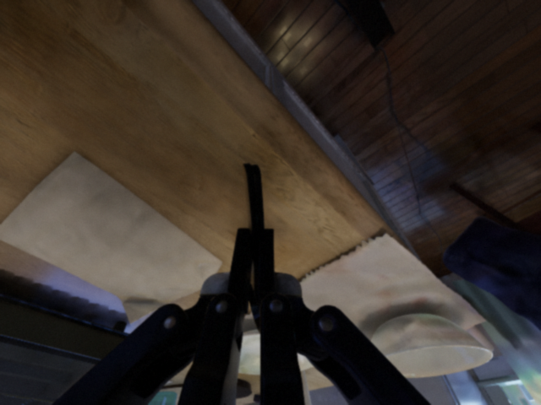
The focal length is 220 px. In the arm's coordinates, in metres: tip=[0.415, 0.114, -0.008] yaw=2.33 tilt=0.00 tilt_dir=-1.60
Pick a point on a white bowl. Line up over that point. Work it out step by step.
White bowl: pixel (410, 343)
Where the gripper would land: (259, 188)
Gap right in the picture ≈ 0.159 m
Gap up in the picture ≈ -0.176 m
Picture right, in the arm's axes = (cos(yaw), sin(yaw)) = (cos(2.33), sin(2.33)) = (-0.688, 0.725)
Picture up, in the arm's axes = (-sin(yaw), cos(yaw)) = (-0.725, -0.688)
Move = gap right × picture right + gap up × picture up = 0.159 × (-0.688, 0.725) + (-0.176) × (-0.725, -0.688) = (0.018, 0.236) m
Goal = tip + move = (0.415, 0.114) + (0.018, 0.236) = (0.433, 0.350) m
Length of the move = √(0.018² + 0.236²) = 0.237 m
Lined up already (within 0.02 m)? 0.237 ≥ 0.02, so no
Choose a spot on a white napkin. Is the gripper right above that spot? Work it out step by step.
White napkin: pixel (57, 219)
Where the gripper would land: (259, 188)
Gap right in the picture ≈ -0.168 m
Gap up in the picture ≈ -0.030 m
Picture right, in the arm's axes = (cos(yaw), sin(yaw)) = (cos(2.33), sin(2.33)) = (-0.688, 0.725)
Picture up, in the arm's axes = (-sin(yaw), cos(yaw)) = (-0.725, -0.688)
Move = gap right × picture right + gap up × picture up = -0.168 × (-0.688, 0.725) + (-0.030) × (-0.725, -0.688) = (0.137, -0.101) m
Goal = tip + move = (0.415, 0.114) + (0.137, -0.101) = (0.552, 0.013) m
Length of the move = √(0.137² + (-0.101)²) = 0.170 m
Lined up (within 0.02 m)? 0.170 ≥ 0.02, so no
